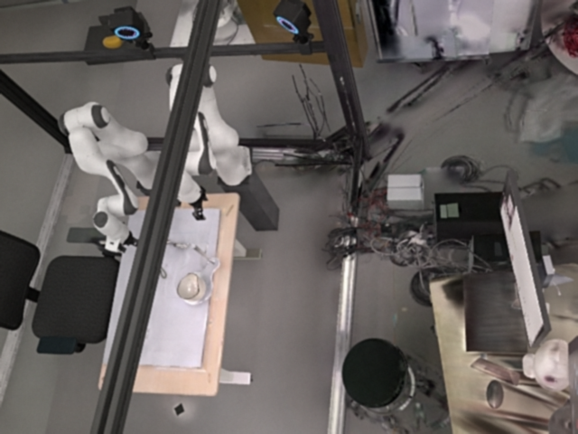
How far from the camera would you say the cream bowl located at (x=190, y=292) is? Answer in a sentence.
Its depth is about 2.75 m.

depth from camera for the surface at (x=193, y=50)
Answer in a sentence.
I'd say 1.24 m.

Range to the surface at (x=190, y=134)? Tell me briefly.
Approximately 1.18 m.

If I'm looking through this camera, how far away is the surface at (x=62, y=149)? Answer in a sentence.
I'd say 4.16 m.

